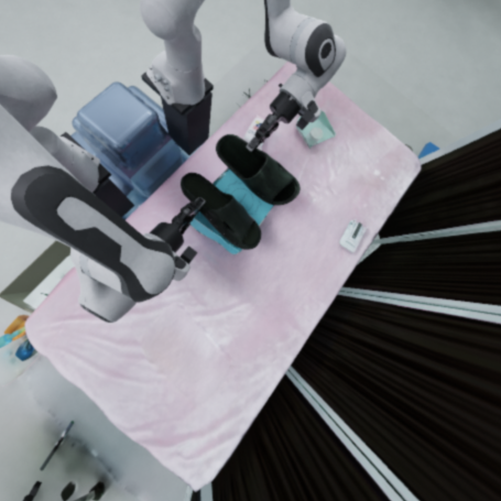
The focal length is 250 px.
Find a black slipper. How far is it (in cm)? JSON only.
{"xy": [239, 227], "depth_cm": 64.8}
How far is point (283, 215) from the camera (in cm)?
88.6
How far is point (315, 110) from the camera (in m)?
0.648
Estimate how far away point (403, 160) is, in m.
1.004
